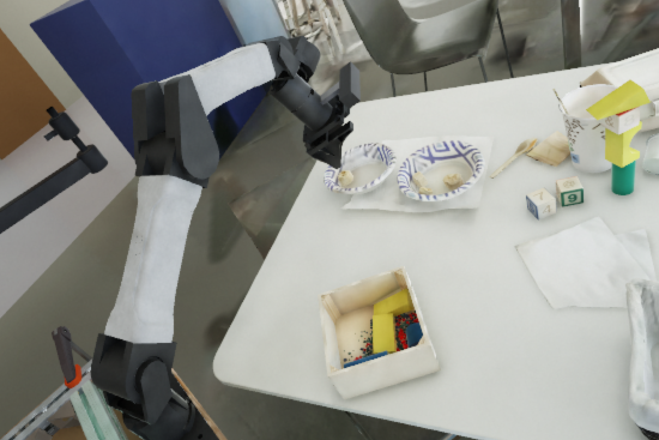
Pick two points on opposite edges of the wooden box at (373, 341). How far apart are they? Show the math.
True span ~ 14.4 cm
Edge pixels: (353, 281), (388, 385)
Span in the image = sqrt((388 - 353)**2 + (385 - 281)**2) = 110 px
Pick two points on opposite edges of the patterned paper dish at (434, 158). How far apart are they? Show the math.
True span ~ 15.2 cm
Edge pixels: (397, 185), (482, 157)
Span in the image = sqrt((482 - 397)**2 + (185 - 157)**2) = 89 px
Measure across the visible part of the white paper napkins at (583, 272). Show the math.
True span ~ 14.6 cm
Edge pixels: (538, 288), (649, 249)
Span in the image = sqrt((649 - 538)**2 + (288 - 249)**2) = 118 px
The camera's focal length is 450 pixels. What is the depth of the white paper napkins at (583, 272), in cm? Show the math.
Depth = focal length * true span / span in the image = 450 * 14.6 / 118 = 55.7 cm
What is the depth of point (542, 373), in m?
0.527
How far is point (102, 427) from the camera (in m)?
0.645
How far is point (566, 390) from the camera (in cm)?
50.5
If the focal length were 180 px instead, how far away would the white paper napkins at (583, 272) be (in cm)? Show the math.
Depth = focal length * true span / span in the image = 180 * 14.6 / 118 = 22.3 cm
